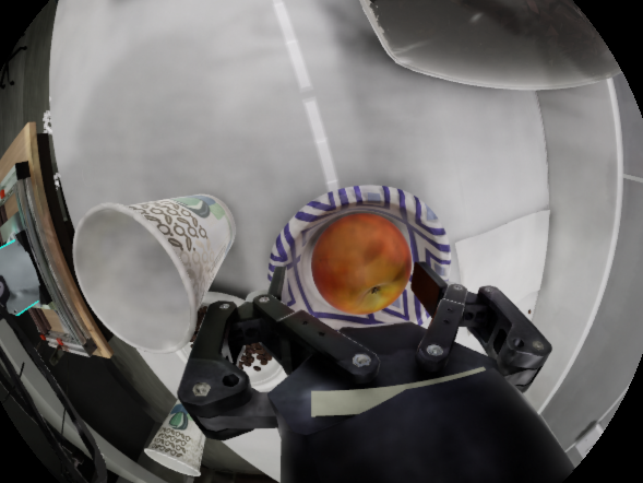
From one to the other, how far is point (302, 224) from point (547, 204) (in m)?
0.297

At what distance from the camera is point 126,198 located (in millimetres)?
187

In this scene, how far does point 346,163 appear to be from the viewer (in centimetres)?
18.9

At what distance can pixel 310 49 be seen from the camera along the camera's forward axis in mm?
155

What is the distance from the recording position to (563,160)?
16.0 cm

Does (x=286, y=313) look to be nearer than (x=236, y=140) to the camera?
Yes

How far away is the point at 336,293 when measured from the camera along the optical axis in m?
0.154

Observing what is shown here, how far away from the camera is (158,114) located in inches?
6.45

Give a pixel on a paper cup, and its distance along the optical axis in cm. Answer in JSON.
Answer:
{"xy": [140, 250], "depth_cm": 14.9}

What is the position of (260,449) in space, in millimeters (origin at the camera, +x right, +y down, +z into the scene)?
(-118, 423, 354)

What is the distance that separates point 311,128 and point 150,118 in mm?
153

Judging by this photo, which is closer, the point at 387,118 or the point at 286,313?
the point at 286,313

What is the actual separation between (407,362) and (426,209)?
4.78 inches

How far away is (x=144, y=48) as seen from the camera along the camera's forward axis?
0.137 metres

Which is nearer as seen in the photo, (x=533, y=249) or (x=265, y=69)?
(x=265, y=69)

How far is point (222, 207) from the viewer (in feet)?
0.604

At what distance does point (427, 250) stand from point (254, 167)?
0.520 feet

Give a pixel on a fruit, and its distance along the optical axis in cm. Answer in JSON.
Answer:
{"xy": [361, 259], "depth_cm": 14.6}

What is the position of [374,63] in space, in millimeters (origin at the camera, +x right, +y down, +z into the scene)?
(46, -146, 160)
